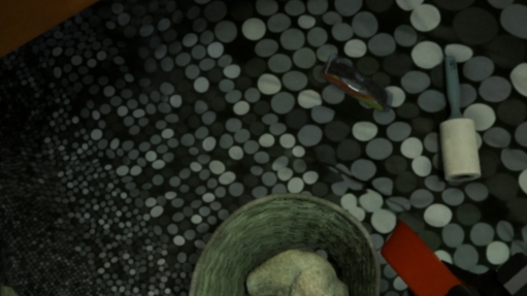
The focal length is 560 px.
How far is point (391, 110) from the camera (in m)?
1.06
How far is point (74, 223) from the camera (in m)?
1.05
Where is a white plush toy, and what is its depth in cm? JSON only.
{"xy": [308, 293], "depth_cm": 89.5}
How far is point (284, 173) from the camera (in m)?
1.04
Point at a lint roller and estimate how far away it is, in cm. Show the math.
Location: (465, 137)
Edge pixels: (448, 55), (463, 181)
Span in the image = √((463 − 448)² + (181 − 55)²) = 127 px
Physical span ≈ 23.7 cm
Distance from the camera = focal length × physical span ÷ span in the image = 560 × 23.7 ÷ 127 = 104.5 cm
